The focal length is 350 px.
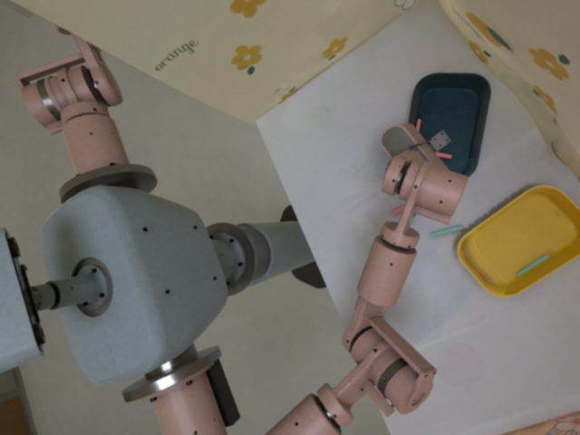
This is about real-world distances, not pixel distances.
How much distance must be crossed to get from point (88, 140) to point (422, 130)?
0.741 meters

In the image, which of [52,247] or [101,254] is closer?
[101,254]

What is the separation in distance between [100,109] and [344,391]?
65.7cm

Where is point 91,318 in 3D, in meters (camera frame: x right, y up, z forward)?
(-0.306, -0.155, 0.534)

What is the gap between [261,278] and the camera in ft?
3.145

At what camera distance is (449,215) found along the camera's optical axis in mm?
473

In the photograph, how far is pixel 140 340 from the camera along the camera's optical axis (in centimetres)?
49.7

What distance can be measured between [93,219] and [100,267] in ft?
0.243

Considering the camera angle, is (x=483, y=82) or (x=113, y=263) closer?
(x=113, y=263)

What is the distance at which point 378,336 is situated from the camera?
54.7 centimetres

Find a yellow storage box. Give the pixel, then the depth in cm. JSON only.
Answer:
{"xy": [514, 228], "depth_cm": 79.8}

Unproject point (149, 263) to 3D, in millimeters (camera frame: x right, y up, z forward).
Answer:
(-213, -70, 529)

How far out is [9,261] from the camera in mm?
384

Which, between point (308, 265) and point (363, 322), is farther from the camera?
point (308, 265)

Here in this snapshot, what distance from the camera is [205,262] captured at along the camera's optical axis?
25.63 inches

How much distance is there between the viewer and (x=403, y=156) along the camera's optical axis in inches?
21.22

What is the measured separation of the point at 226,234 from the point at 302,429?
47.3 centimetres

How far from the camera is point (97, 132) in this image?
63.1 cm
